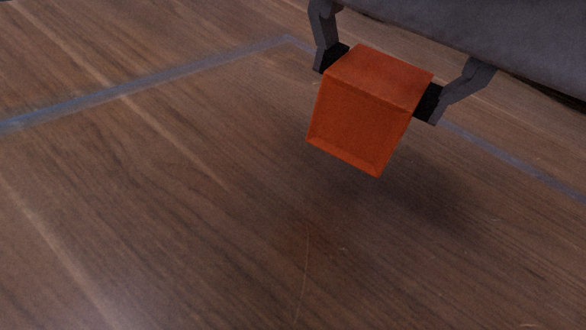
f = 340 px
1. At what distance from the camera does the orange block at (349,104) appear?
7.7 inches
2. At what distance from the camera does the surface at (178,212) appear?
9.1 inches
3. At what distance from the camera does the surface at (529,140) appear?
15.4 inches
4. At what distance from the camera does the surface at (497,285) appear?
9.4 inches
5. At what distance from the camera does the surface at (277,247) appear?
8.9 inches
